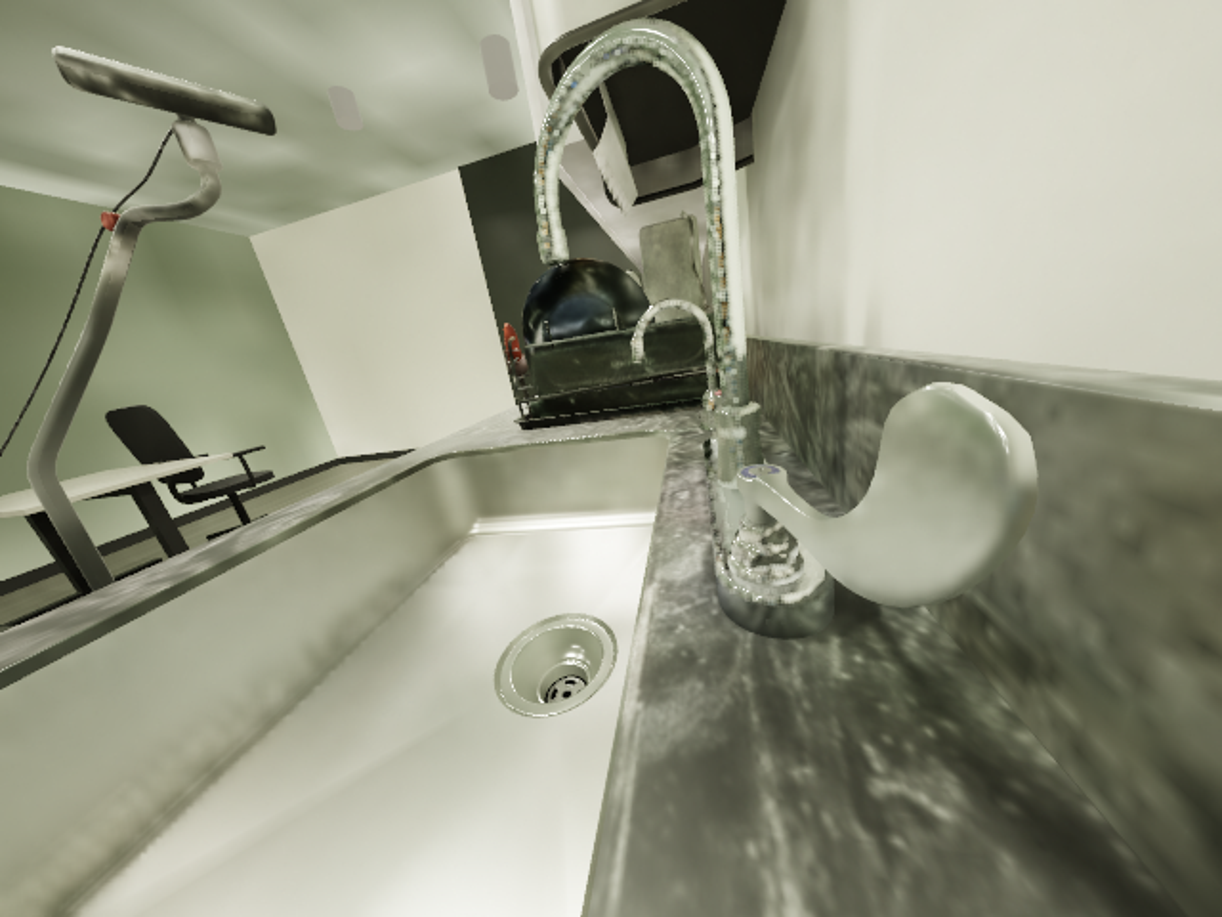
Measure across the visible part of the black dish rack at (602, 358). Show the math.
Physical span ≈ 14.8 cm
Edge pixels: (602, 332), (612, 420)
Span in the image = √((612 - 602)² + (420 - 332)²) = 89 px
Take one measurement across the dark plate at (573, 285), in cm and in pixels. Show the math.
Physical span ≈ 19.7 cm
Edge pixels: (523, 307), (639, 286)
Span in the image = √((639 - 523)² + (307 - 286)²) = 118 px
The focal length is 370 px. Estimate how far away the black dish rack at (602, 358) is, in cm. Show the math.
Distance = focal length · physical span / span in the image = 370 · 14.8 / 89 = 61.5 cm
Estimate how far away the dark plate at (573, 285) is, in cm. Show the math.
Distance = focal length · physical span / span in the image = 370 · 19.7 / 118 = 61.8 cm
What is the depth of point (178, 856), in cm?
24.2
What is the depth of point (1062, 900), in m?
0.078
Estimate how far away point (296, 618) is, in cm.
38.5
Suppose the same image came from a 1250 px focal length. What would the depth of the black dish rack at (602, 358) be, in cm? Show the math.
Distance = focal length · physical span / span in the image = 1250 · 14.8 / 89 = 207.9 cm
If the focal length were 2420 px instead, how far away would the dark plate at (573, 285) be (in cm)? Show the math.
Distance = focal length · physical span / span in the image = 2420 · 19.7 / 118 = 404.0 cm
